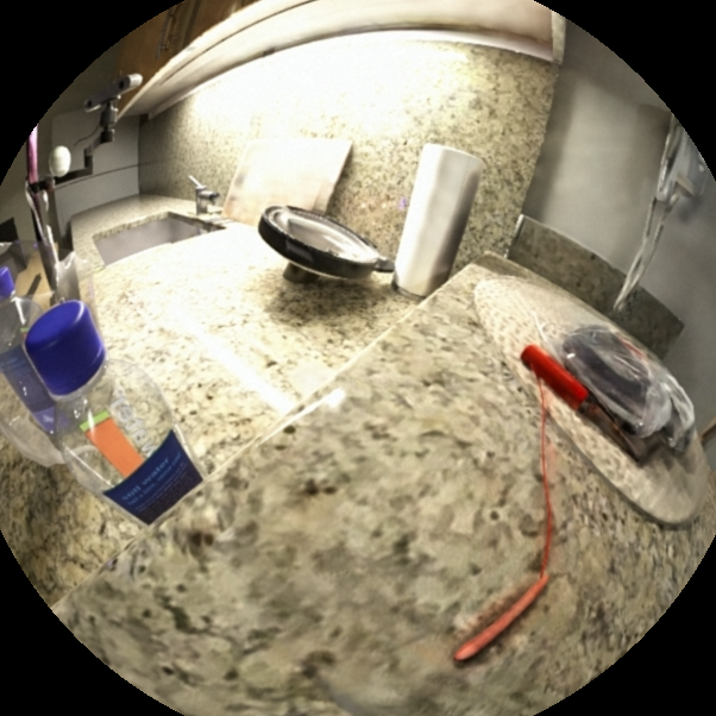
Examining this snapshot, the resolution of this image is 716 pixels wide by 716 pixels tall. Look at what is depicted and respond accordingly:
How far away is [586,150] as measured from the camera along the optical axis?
287 mm

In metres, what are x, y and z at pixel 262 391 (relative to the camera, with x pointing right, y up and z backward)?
(-0.102, -0.036, -0.279)

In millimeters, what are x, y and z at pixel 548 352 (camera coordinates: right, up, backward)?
(176, 5, -210)

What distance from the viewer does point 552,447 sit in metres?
0.133

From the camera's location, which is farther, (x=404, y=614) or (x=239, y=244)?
(x=239, y=244)

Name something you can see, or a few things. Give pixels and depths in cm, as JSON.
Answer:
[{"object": "water bottle", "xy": [133, 464], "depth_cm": 7.7}, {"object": "clear plastic package", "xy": [607, 371], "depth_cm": 15.5}, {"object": "red cylinder", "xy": [550, 365], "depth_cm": 16.7}, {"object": "cutting board", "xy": [271, 182], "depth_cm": 67.0}, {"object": "paper towel roll", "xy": [448, 170], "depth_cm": 34.2}]

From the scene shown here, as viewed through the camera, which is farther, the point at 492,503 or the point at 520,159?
the point at 520,159

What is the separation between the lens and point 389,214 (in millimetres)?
601

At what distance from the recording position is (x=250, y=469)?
10.1cm

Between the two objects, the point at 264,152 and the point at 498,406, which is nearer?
the point at 498,406

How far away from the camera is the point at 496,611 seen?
0.064m

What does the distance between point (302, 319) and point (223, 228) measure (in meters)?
0.576

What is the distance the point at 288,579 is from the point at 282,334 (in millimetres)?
316

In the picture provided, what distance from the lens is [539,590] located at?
6.5cm

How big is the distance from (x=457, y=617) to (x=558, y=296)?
0.470 meters

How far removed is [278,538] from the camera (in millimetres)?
82

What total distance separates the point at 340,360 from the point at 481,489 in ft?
0.816

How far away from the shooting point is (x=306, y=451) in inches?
4.43
